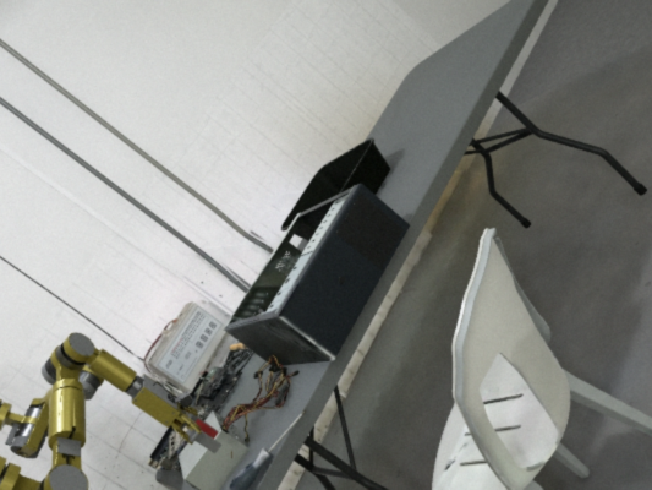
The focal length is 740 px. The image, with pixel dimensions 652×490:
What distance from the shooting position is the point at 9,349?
2.67 m

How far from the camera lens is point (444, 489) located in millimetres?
1594

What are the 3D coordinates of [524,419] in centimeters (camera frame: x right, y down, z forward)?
(41.6, 36.6, 157.2)

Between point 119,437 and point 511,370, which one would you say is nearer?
point 511,370

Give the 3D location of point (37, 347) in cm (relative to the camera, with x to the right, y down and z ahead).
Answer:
(-107.0, 37.8, 271.5)

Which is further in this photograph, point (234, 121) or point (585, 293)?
point (234, 121)

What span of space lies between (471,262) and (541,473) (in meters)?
1.24

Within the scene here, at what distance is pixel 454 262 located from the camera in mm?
3276

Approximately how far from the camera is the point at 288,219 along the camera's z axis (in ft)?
8.13

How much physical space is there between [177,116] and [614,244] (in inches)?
71.54

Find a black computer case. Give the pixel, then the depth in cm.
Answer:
[326, 298], 170.6 cm

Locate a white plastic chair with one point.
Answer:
(498,312)

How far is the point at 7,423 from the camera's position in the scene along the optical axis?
6.506ft

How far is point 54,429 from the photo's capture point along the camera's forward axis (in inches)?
52.63

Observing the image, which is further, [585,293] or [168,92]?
[168,92]

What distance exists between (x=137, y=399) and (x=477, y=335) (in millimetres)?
699

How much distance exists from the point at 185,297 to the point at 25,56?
114.8 centimetres

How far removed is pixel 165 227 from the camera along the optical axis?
301.6 cm

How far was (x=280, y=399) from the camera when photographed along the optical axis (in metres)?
1.77
